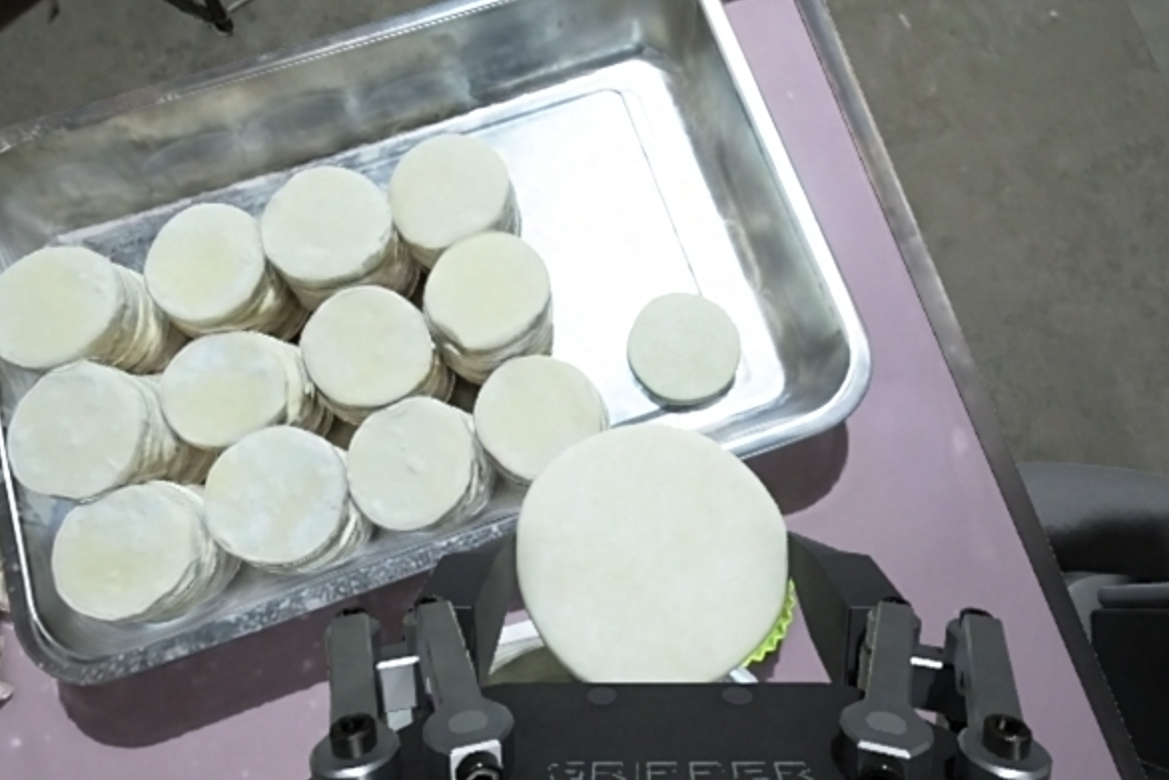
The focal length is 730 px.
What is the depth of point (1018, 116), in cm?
139.5
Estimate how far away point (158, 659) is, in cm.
36.9
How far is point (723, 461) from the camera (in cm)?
19.7
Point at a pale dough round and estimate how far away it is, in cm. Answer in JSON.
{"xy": [707, 545], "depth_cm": 19.3}
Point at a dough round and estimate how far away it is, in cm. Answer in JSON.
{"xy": [489, 270], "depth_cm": 40.6}
